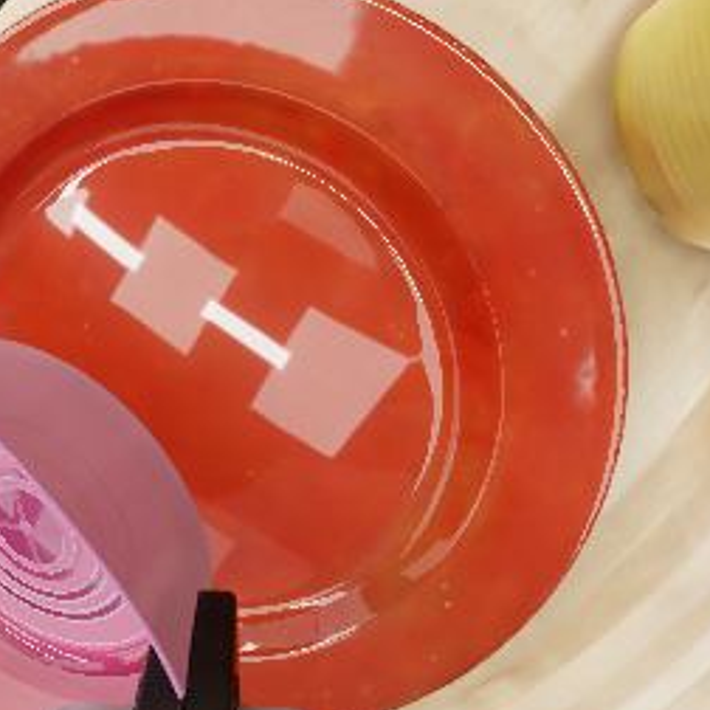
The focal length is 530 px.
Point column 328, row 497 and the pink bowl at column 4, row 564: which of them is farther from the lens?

Point column 328, row 497.

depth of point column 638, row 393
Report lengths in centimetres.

16.0 centimetres.

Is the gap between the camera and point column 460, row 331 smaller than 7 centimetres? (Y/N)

N.

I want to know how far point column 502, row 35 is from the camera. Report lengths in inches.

5.4 inches.

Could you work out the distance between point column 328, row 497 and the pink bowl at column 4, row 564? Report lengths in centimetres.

9.7 centimetres.

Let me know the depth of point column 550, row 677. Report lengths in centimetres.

18.4 centimetres.

